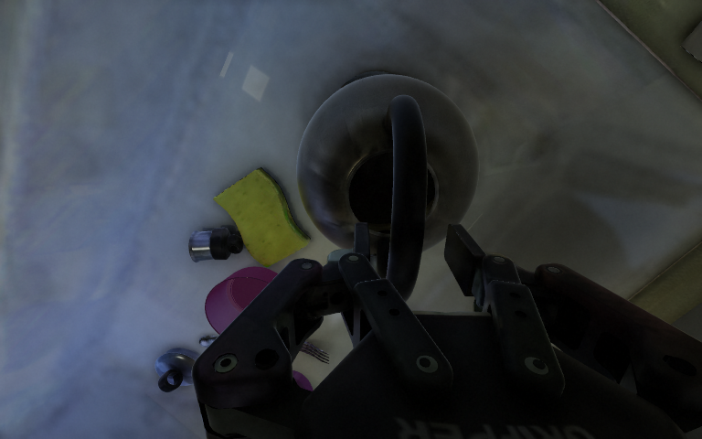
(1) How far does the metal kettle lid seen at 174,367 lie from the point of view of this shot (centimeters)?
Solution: Roughly 48.4 centimeters
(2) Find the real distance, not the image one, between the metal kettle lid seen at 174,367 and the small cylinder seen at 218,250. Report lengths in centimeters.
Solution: Roughly 25.2 centimeters
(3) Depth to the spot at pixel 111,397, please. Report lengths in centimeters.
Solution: Roughly 47.2 centimeters
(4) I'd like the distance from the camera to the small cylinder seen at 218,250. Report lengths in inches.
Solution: Roughly 15.1 inches
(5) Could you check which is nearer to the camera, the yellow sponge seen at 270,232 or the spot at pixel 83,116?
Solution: The spot at pixel 83,116
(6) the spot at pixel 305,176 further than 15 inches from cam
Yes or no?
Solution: No
